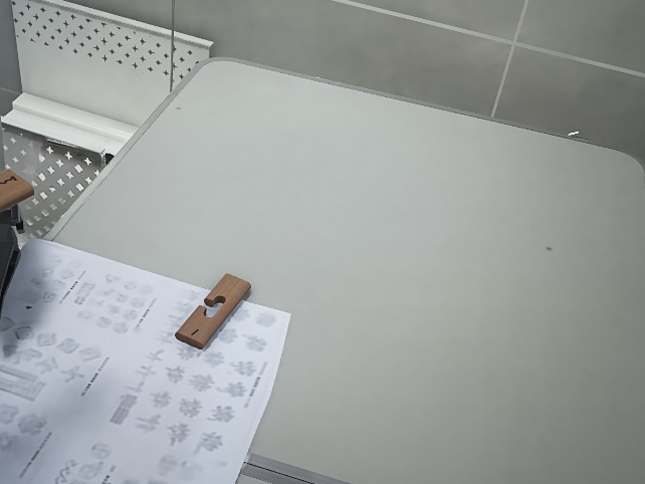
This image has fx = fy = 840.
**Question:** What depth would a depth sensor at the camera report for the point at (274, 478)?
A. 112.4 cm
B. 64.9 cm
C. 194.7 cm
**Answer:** B.

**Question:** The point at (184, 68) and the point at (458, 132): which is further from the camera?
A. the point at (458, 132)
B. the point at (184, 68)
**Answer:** B.

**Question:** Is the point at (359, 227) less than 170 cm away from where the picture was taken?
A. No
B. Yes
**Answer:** B.

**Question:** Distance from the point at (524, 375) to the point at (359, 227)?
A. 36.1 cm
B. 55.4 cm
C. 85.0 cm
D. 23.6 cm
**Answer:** D.

